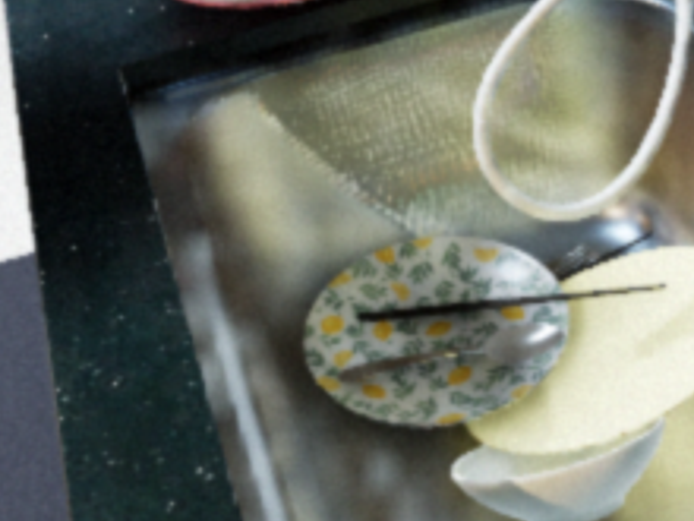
Operator: Now determine: the yellow plate at (682, 323) or the spot at (74, 355), which is farther from the camera?
Robot: The yellow plate at (682, 323).
Operator: Now determine: the spot at (307, 333) or the spot at (124, 225), which is farther from the camera?
Robot: The spot at (307, 333).
Operator: What is the depth value of the spot at (673, 228) (cm)?
Robot: 105.7 centimetres.
Operator: Checking: how far is the spot at (124, 225) from the yellow plate at (682, 323) (cm)?
Robot: 39.3 centimetres.
